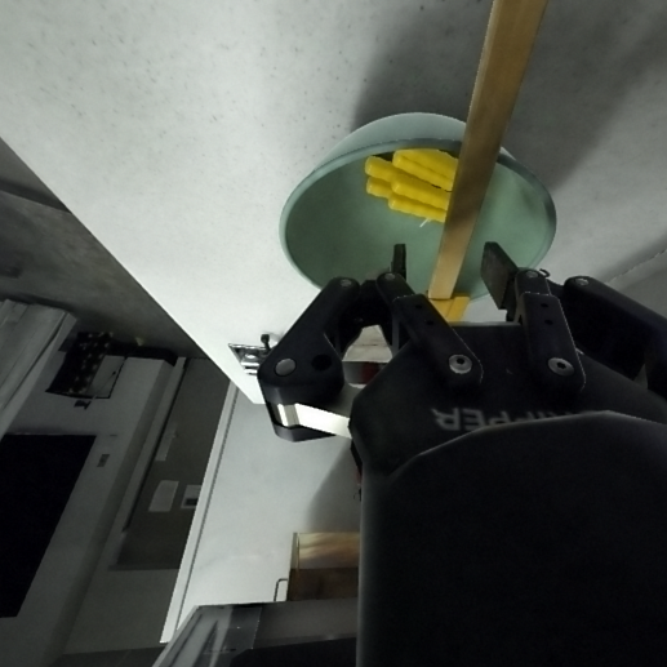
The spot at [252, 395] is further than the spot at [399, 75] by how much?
My estimate is 1263 millimetres.

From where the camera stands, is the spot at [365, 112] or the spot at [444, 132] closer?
Looks like the spot at [444, 132].

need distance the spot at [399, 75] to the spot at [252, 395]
The distance is about 1363 millimetres.

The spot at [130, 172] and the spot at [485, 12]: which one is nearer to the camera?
The spot at [485, 12] is in front.

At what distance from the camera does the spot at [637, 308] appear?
Approximately 85 millimetres.

